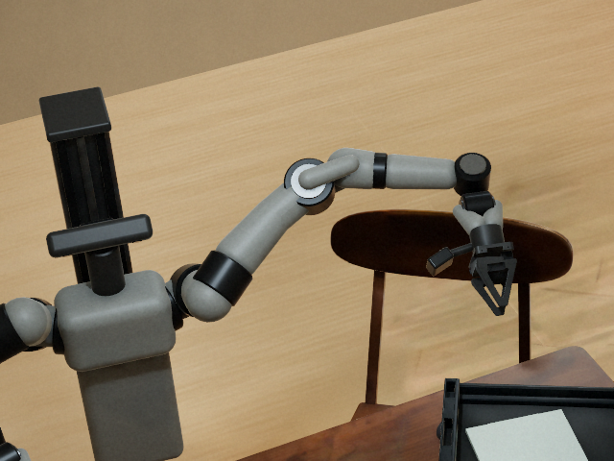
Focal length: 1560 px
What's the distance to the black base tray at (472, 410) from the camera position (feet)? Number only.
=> 8.5
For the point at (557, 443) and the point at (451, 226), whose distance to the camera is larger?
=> point at (451, 226)
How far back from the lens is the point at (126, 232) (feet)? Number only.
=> 8.7
